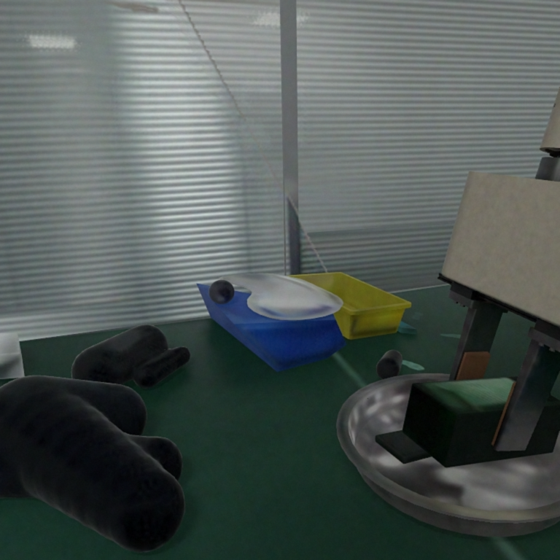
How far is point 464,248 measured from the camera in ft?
1.199

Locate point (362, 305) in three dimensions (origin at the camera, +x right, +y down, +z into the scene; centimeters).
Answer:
(12.5, 3.8, 73.8)

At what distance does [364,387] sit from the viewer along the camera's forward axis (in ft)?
1.464

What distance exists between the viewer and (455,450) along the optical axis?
1.066 feet

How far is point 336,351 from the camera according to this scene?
60.6 centimetres

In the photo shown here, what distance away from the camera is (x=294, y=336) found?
574mm

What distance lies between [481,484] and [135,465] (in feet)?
0.824

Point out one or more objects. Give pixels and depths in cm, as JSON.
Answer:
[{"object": "black lumpy mass", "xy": [55, 436], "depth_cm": 34.2}, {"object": "blue bin", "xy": [291, 341], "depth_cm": 57.1}]

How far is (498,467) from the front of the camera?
1.257ft

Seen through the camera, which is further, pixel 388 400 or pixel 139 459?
pixel 388 400

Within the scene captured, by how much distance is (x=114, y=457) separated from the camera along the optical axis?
0.325m

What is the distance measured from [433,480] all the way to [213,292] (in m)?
0.360

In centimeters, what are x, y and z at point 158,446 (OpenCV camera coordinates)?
(-8.9, 12.3, 35.9)

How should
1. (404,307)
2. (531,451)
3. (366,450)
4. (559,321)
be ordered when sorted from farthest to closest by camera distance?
1. (404,307)
2. (366,450)
3. (531,451)
4. (559,321)

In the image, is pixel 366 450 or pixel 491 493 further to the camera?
pixel 366 450

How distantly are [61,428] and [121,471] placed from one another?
0.064 metres

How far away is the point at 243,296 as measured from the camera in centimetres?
68.2

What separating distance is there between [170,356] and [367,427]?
0.778 ft
